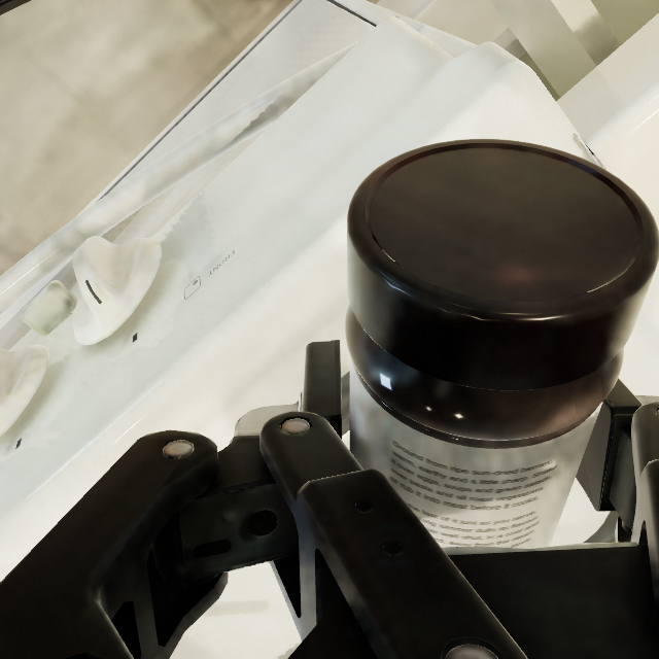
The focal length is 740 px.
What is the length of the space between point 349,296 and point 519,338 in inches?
1.14

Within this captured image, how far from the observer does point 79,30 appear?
104.9cm

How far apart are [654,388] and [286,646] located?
224 mm

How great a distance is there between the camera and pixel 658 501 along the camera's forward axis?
0.303 feet

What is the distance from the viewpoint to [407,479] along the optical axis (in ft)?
0.397

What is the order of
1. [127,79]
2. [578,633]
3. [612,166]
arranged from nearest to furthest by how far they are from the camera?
[578,633]
[612,166]
[127,79]

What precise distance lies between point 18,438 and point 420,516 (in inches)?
9.93

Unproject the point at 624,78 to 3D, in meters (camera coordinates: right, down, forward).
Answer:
(0.100, -0.085, 0.251)

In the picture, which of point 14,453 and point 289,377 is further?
point 14,453

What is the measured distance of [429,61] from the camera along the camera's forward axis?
0.271m

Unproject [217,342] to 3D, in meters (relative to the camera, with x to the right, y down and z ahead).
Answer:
(-0.040, 0.005, 0.264)

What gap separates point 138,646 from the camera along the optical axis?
0.099 m

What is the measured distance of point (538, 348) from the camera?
94 mm

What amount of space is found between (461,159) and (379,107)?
16.9cm

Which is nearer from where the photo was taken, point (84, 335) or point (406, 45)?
point (406, 45)

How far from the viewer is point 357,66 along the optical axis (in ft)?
1.042

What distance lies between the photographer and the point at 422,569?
8.1 centimetres
